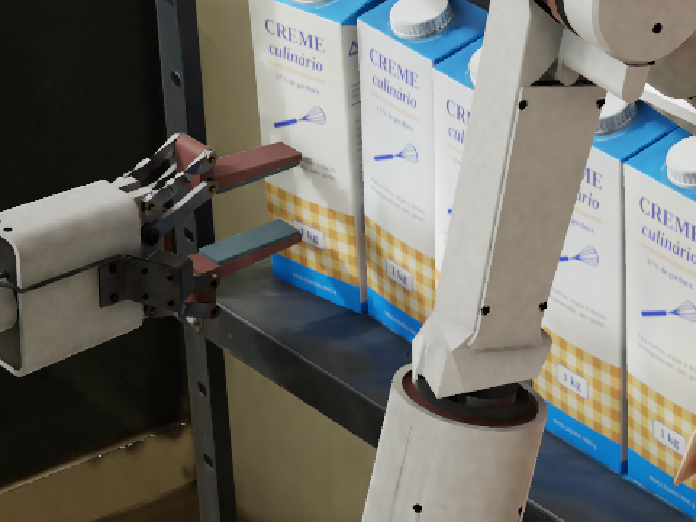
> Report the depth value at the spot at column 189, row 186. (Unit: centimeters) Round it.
The spot at column 189, row 186 sits about 181cm away.
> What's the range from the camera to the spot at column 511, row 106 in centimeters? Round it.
Looks like 102cm.
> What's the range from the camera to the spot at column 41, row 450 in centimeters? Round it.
That's 255cm.
